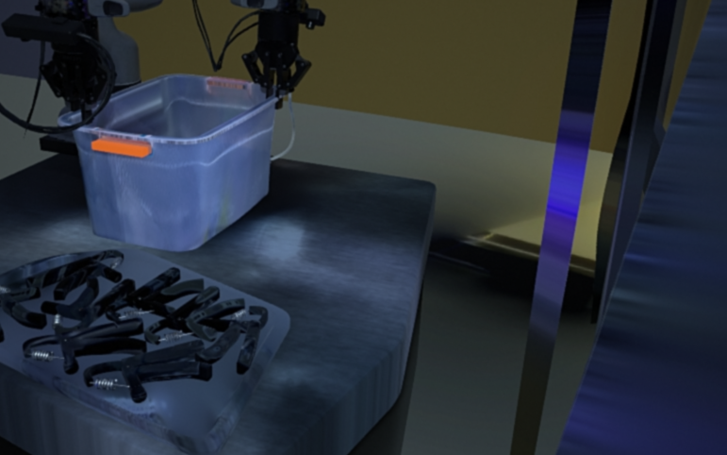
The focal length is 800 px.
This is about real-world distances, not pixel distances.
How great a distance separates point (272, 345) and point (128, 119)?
0.63 m

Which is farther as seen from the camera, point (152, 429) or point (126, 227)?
point (126, 227)

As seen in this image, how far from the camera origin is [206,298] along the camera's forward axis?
3.911 ft

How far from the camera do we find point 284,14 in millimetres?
1444

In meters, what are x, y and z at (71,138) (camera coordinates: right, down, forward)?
(-0.643, -0.197, 1.800)

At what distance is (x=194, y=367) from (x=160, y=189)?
0.40 meters

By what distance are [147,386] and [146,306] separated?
17.7 centimetres

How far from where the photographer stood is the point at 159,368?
1.02m

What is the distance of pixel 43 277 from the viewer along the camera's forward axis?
4.026 feet

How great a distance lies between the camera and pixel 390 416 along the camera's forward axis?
4.006 feet

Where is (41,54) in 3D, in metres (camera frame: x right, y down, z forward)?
(-0.684, -0.369, 1.740)

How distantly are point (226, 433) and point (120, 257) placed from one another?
1.566 ft

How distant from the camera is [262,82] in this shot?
4.964 feet

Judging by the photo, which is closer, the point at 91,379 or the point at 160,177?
the point at 91,379

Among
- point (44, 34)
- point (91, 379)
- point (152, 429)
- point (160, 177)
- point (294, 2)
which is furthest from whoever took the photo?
point (294, 2)

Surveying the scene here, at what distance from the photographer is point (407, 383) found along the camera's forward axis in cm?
161.2

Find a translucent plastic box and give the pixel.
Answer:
(173, 129)

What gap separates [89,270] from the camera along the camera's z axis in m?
1.25
